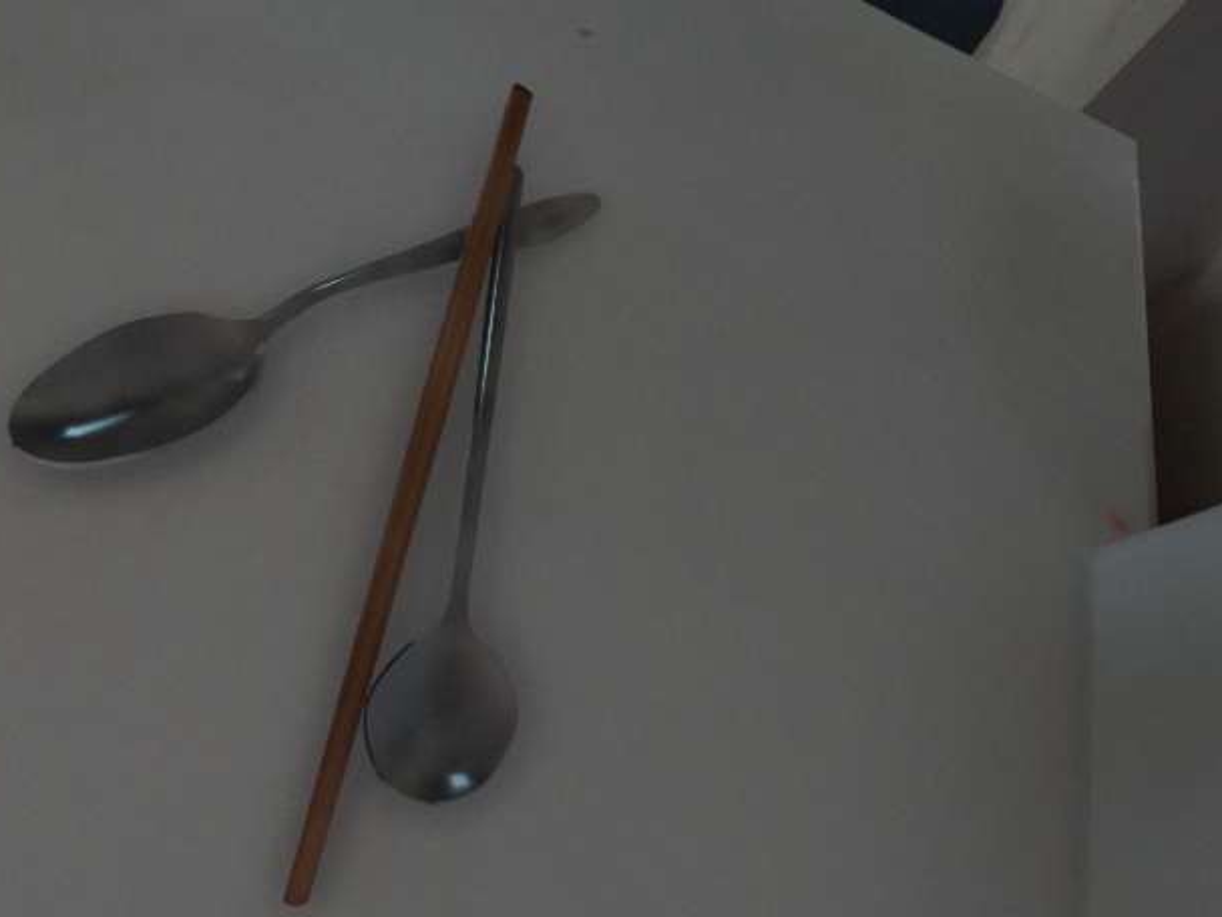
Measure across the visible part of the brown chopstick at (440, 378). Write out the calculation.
Real size ≈ 23.1 cm
Endpoints: (295, 906), (522, 86)
Apparent size = √((522 - 295)² + (906 - 86)²) = 851 px
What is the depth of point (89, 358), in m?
0.14
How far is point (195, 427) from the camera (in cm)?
14.2
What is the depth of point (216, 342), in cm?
15.5
